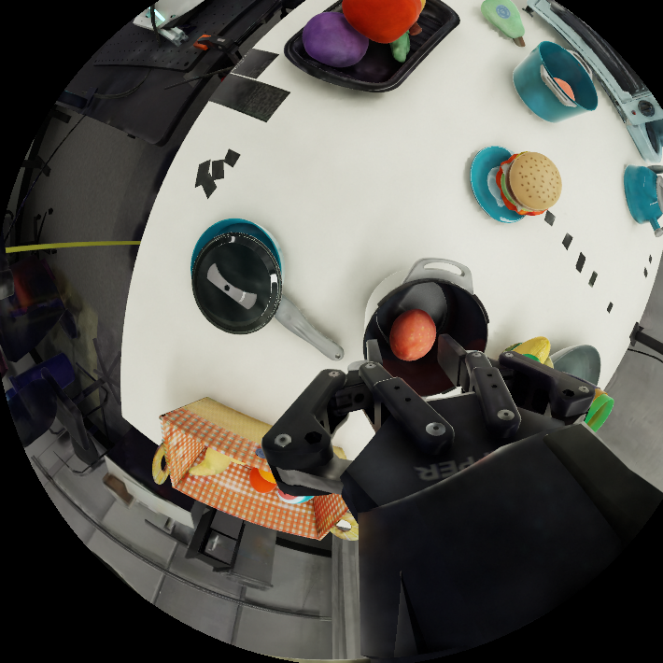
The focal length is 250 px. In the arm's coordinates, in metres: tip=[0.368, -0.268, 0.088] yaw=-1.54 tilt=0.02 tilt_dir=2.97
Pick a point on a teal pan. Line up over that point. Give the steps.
Teal pan: pixel (306, 333)
Spot straight below the gripper: (384, 306)
Gap right in the picture ≈ -0.087 m
Gap up in the picture ≈ -0.019 m
Picture right, in the arm's axes = (cos(yaw), sin(yaw)) = (cos(-1.54), sin(-1.54)) = (0.031, -1.000)
Picture up, in the arm's axes = (-sin(yaw), cos(yaw)) = (1.000, 0.031)
Move = gap right * picture right + gap up * picture up = -0.087 * (0.031, -1.000) + (-0.019) * (1.000, 0.031) = (-0.022, 0.086) m
Target = tip + move = (0.368, -0.268) + (-0.022, 0.086) = (0.346, -0.182) m
Distance to move = sqrt((-0.022)^2 + 0.086^2) = 0.089 m
Lined up already (within 0.02 m)? 0.089 >= 0.02, so no
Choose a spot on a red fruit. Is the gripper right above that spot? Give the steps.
Red fruit: pixel (412, 339)
Spot straight below the gripper: (384, 306)
Gap right in the picture ≈ 0.020 m
Gap up in the picture ≈ -0.022 m
Picture right, in the arm's axes = (cos(yaw), sin(yaw)) = (cos(-1.54), sin(-1.54)) = (0.031, -1.000)
Picture up, in the arm's axes = (-sin(yaw), cos(yaw)) = (1.000, 0.031)
Move = gap right * picture right + gap up * picture up = 0.020 * (0.031, -1.000) + (-0.022) * (1.000, 0.031) = (-0.021, -0.021) m
Target = tip + move = (0.368, -0.268) + (-0.021, -0.021) = (0.347, -0.289) m
Distance to move = sqrt((-0.021)^2 + (-0.021)^2) = 0.030 m
Lined up (within 0.02 m)? 0.030 >= 0.02, so no
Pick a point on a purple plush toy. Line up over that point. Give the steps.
Purple plush toy: pixel (340, 48)
Spot straight below the gripper: (384, 306)
Gap right in the picture ≈ -0.033 m
Gap up in the picture ≈ 0.295 m
Picture right, in the arm's axes = (cos(yaw), sin(yaw)) = (cos(-1.54), sin(-1.54)) = (0.031, -1.000)
Picture up, in the arm's axes = (-sin(yaw), cos(yaw)) = (1.000, 0.031)
Move = gap right * picture right + gap up * picture up = -0.033 * (0.031, -1.000) + 0.295 * (1.000, 0.031) = (0.294, 0.042) m
Target = tip + move = (0.368, -0.268) + (0.294, 0.042) = (0.662, -0.226) m
Distance to move = sqrt(0.294^2 + 0.042^2) = 0.297 m
Lined up already (within 0.02 m)? 0.297 >= 0.02, so no
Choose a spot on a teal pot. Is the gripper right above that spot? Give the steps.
Teal pot: pixel (556, 105)
Spot straight below the gripper: (384, 306)
Gap right in the picture ≈ 0.238 m
Gap up in the picture ≈ 0.264 m
Picture right, in the arm's axes = (cos(yaw), sin(yaw)) = (cos(-1.54), sin(-1.54)) = (0.031, -1.000)
Picture up, in the arm's axes = (-sin(yaw), cos(yaw)) = (1.000, 0.031)
Move = gap right * picture right + gap up * picture up = 0.238 * (0.031, -1.000) + 0.264 * (1.000, 0.031) = (0.271, -0.230) m
Target = tip + move = (0.368, -0.268) + (0.271, -0.230) = (0.639, -0.498) m
Distance to move = sqrt(0.271^2 + (-0.230)^2) = 0.355 m
Lined up (within 0.02 m)? 0.355 >= 0.02, so no
